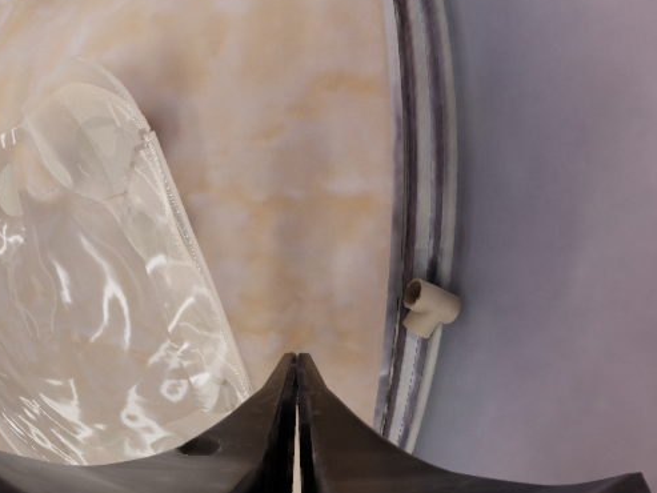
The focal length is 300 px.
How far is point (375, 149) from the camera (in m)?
0.118
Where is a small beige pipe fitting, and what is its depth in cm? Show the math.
Position in the image: (429, 311)
Edge pixels: (415, 334), (439, 287)
Apparent size = √((439 - 415)² + (334 - 287)²) = 53 px
True size ≈ 3.1 cm
Depth = focal length × true size / apparent size = 300 × 3.1 / 53 = 17.5 cm
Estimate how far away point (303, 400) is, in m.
0.070
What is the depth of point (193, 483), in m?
0.025
